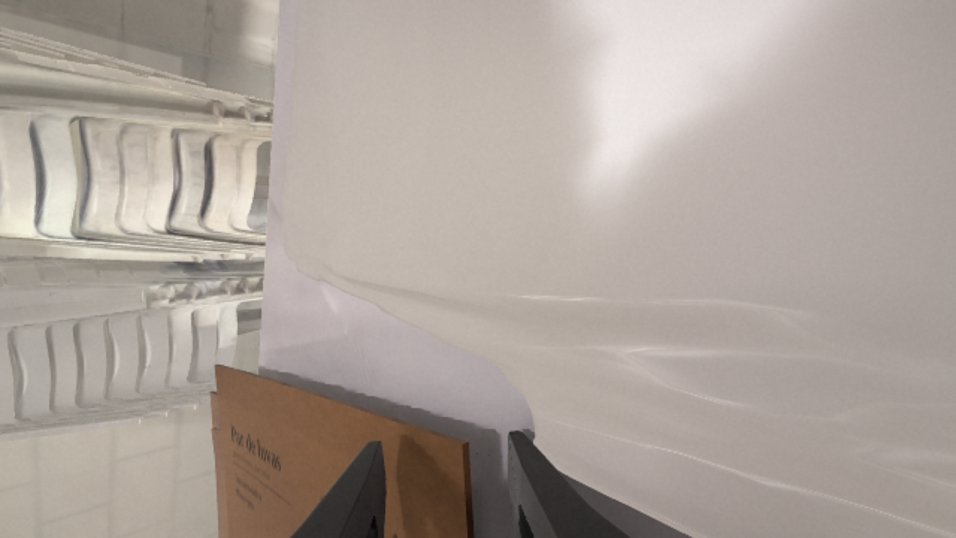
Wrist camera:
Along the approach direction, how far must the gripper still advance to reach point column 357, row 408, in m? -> 0.024 meters
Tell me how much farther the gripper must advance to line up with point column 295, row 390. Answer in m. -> 0.052 meters
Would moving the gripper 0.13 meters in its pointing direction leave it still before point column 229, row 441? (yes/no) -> no
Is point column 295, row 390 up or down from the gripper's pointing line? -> down
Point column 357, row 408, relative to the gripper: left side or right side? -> left
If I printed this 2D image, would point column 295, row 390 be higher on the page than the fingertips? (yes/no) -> yes
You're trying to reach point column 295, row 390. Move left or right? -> left
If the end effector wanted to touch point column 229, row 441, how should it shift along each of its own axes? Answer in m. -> 0.100 meters left, 0.074 meters down, 0.091 meters forward
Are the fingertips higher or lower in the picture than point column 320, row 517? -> higher
